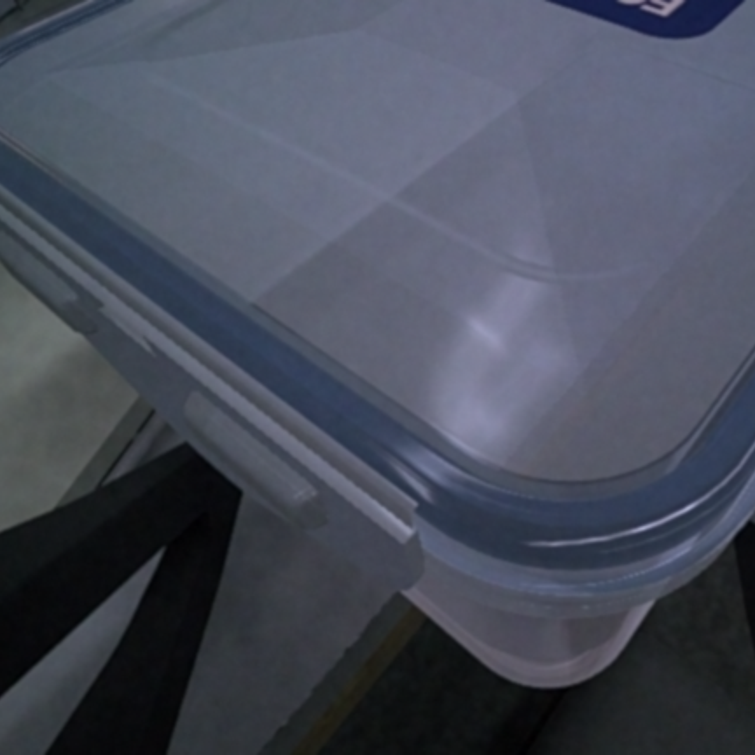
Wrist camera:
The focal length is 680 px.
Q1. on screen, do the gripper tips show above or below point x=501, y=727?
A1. The gripper tips appear above point x=501, y=727 in the photo.

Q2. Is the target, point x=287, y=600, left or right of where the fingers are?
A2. I'm going with left.

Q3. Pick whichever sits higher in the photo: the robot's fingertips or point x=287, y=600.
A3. In the photo, the robot's fingertips appear higher than point x=287, y=600.

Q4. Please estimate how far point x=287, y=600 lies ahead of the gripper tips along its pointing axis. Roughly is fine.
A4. Still 0.01 m.

